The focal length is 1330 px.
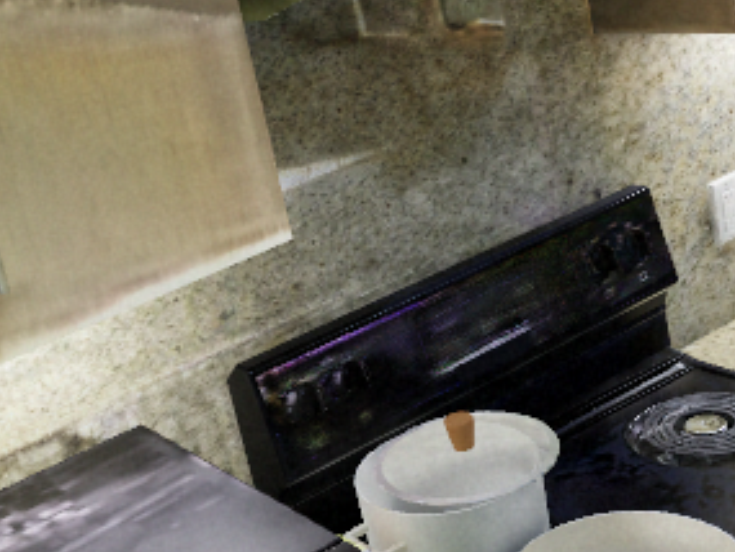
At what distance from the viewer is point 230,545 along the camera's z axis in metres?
1.34

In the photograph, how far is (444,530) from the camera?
1.59m

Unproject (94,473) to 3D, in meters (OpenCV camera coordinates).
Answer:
(-0.320, 0.231, 1.553)

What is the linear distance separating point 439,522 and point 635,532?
24.8 centimetres

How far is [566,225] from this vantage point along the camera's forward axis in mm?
2000

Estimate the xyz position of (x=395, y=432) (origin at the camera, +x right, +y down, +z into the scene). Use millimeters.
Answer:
(38, 215, 1860)

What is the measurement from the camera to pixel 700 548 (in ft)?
5.27

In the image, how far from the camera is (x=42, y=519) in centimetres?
147.0

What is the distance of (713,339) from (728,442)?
0.49 m

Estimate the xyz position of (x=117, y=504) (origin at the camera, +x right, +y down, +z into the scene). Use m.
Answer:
(-0.277, 0.252, 1.471)

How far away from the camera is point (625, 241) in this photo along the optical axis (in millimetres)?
2053

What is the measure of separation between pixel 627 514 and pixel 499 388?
1.232 feet

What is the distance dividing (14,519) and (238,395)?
374mm

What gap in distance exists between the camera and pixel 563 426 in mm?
2015

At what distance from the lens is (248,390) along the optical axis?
1727 millimetres

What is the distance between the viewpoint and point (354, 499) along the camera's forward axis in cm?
185.4

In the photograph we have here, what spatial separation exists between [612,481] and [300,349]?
1.552 feet
